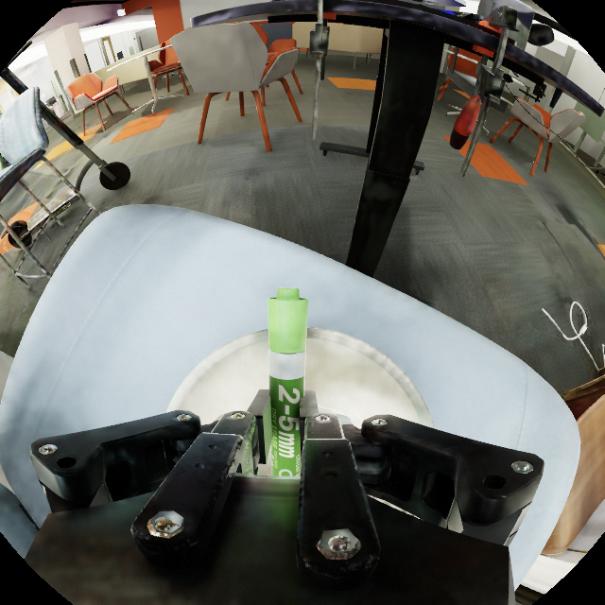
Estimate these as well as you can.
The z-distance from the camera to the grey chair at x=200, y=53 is 0.848 metres.
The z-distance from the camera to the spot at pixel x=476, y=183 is 1.325 metres.
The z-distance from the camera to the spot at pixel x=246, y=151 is 1.407 metres.
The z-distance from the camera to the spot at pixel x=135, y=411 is 0.157 metres.
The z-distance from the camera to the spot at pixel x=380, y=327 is 0.192 metres.
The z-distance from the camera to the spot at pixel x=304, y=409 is 0.097 metres.
